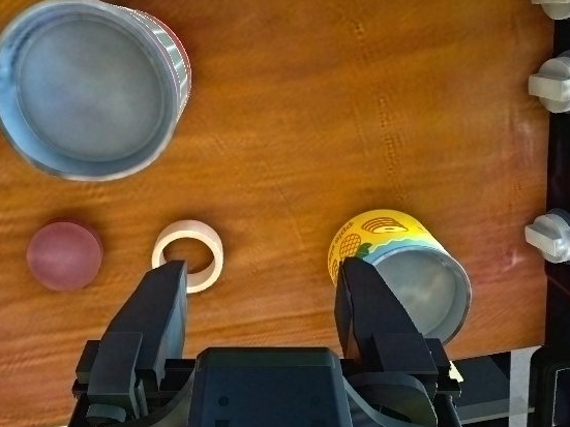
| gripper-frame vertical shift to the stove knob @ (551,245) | 5.2 centimeters down |
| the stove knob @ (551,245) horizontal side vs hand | right |
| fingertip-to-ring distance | 10.4 centimeters |
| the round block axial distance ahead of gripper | 8.1 centimeters |
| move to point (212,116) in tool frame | 2.6 centimeters left, 1.6 centimeters up, 11.6 centimeters forward |
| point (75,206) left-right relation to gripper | left |
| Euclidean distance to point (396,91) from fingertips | 15.0 centimeters |
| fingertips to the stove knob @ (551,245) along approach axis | 8.7 centimeters |
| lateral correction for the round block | 10.3 centimeters left |
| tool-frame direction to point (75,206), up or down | down |
